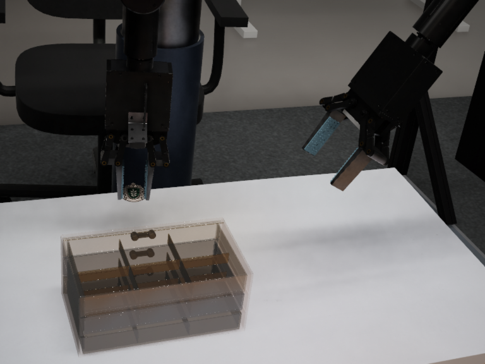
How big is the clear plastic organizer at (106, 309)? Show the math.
Physical span ≈ 25.5 cm
Opposite edges: (62, 297), (250, 267)
Span in the image = sqrt((250 - 62)^2 + (297 - 267)^2) = 190 px
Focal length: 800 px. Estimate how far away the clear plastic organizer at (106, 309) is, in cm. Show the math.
Distance from the camera = focal length * physical span / span in the image = 800 * 25.5 / 190 = 107.4 cm
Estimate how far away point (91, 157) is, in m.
2.70
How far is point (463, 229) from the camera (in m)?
2.57
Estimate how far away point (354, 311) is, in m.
1.18
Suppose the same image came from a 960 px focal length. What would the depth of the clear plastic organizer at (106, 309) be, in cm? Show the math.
Distance from the camera = focal length * physical span / span in the image = 960 * 25.5 / 190 = 128.8 cm
